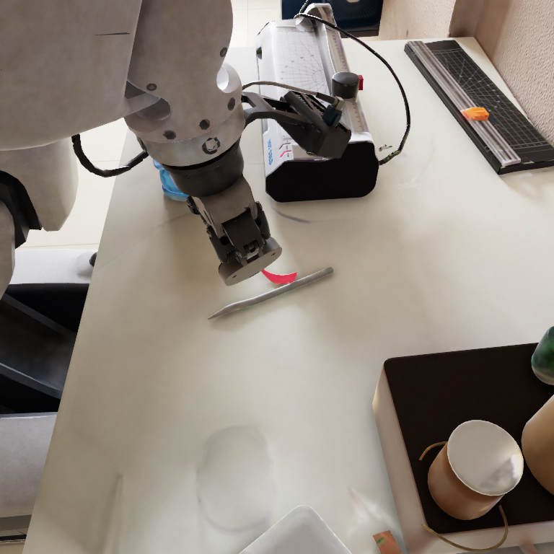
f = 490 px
Comparing the black paper trimmer near (521, 149) and the grey pen near (252, 300), the smaller distance from the camera belongs to the grey pen.
From where the picture was taken, the black cord near (404, 137) is about 64.8 cm away.
Comparing the small copper-gold cylinder near (462, 491) and the spot at (25, 97), the smaller distance from the camera belongs to the spot at (25, 97).
From the spot at (60, 214) to the black cord near (404, 137) it is 47.0 cm.
The camera is separated from the spot at (280, 182) by 60.4 cm.
Going straight from the grey pen near (252, 300) to the black paper trimmer near (521, 149) covers 43.7 cm.
The distance between the camera and the spot at (313, 84) comes out to 69.2 cm.
Taking depth into account, the small copper-gold cylinder near (462, 491) and the spot at (280, 182) are 41.1 cm apart.
